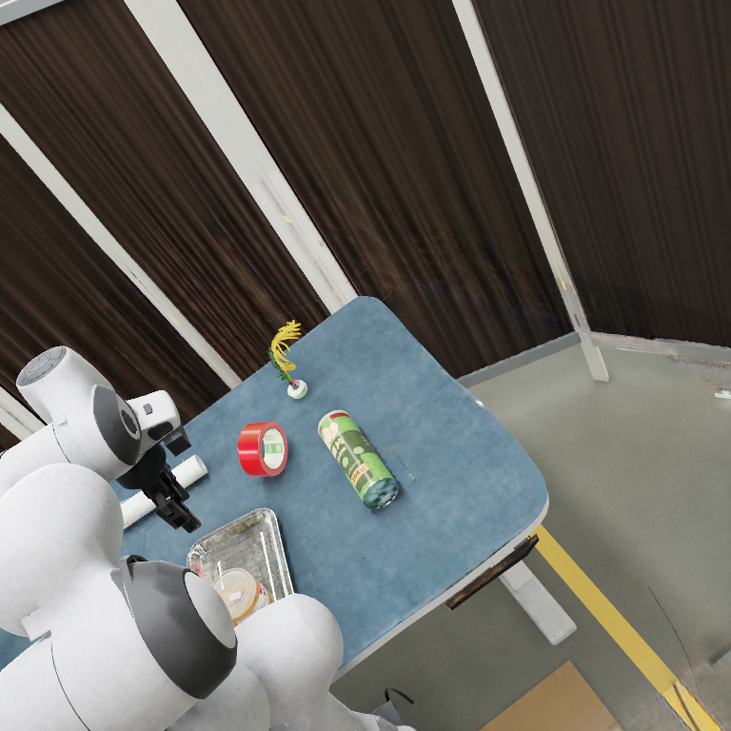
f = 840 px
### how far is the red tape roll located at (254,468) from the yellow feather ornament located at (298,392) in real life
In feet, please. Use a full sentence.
Measured in 3D, the distance from the yellow feather ornament located at (298,392) to the red tape roll located at (254,468) is 0.7 feet.

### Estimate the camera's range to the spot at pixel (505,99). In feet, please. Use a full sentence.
The spot at pixel (505,99) has a depth from the camera of 5.6 feet.

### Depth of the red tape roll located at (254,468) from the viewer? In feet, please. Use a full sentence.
The z-distance from the camera to the red tape roll located at (254,468) is 5.1 feet.

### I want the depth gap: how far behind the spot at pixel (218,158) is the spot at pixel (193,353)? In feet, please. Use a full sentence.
The range offset of the spot at pixel (193,353) beyond the spot at pixel (218,158) is 1.8 feet.

